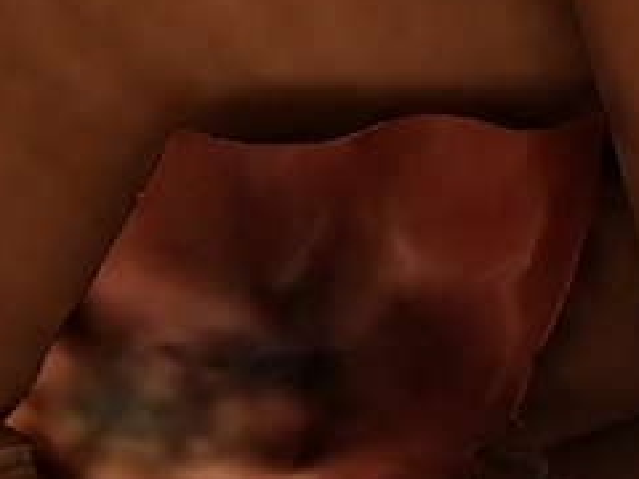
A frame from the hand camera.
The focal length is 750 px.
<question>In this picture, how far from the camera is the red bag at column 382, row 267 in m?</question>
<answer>0.107 m</answer>
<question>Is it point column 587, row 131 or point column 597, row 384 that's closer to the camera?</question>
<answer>Point column 587, row 131</answer>
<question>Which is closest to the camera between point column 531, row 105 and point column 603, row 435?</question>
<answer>Point column 531, row 105</answer>
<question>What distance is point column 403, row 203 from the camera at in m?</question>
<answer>0.106 m</answer>
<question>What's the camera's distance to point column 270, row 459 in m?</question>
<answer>0.119 m</answer>
